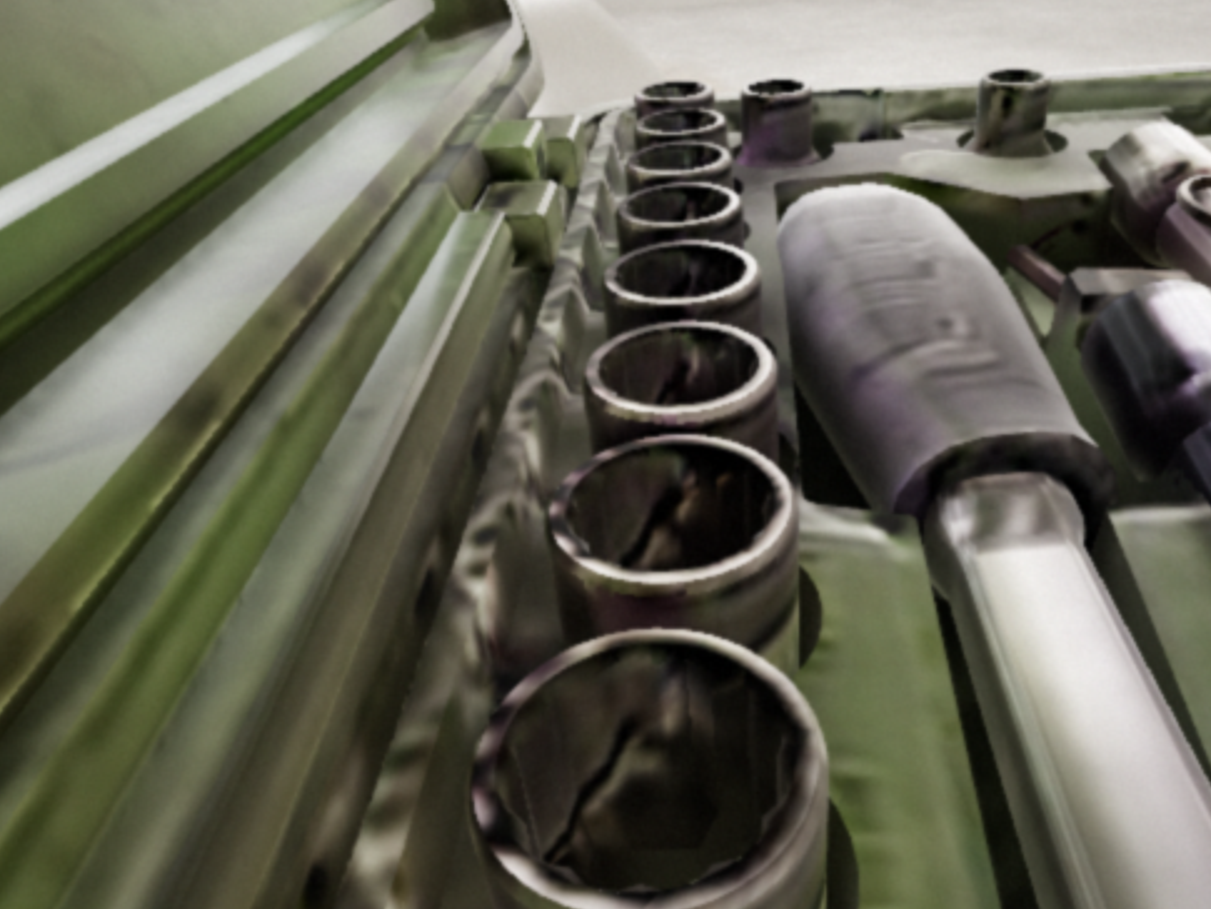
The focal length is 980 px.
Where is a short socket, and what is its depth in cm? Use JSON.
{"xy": [625, 822], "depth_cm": 8.8}
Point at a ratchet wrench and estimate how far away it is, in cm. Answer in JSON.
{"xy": [957, 353], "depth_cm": 13.0}
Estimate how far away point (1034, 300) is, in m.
0.190
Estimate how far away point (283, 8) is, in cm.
17.0
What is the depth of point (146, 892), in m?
0.064
